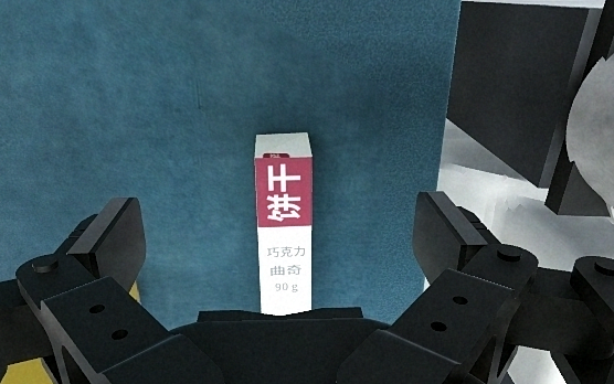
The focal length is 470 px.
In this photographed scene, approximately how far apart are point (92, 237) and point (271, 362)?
0.064 metres

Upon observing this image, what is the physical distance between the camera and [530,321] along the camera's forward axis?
10.4 cm

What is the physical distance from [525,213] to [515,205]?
21 mm

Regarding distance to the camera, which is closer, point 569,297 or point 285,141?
point 569,297

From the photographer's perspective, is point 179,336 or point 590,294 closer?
point 179,336

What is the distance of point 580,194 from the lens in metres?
0.391

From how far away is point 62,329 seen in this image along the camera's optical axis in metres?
0.074

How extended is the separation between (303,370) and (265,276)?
11.94 inches

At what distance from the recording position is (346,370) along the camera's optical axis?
6.2 cm

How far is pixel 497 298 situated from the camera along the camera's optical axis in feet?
0.269

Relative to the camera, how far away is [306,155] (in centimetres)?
34.3

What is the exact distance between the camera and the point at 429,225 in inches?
5.37

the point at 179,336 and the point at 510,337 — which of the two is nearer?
the point at 179,336

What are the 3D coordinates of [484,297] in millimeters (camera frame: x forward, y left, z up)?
(82, -31, -18)

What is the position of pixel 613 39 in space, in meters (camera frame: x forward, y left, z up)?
(0.345, -0.214, 0.106)

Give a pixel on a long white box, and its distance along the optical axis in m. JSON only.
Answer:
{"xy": [289, 208], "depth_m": 0.353}

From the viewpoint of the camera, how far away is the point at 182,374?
61 mm

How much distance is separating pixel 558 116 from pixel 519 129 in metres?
0.059
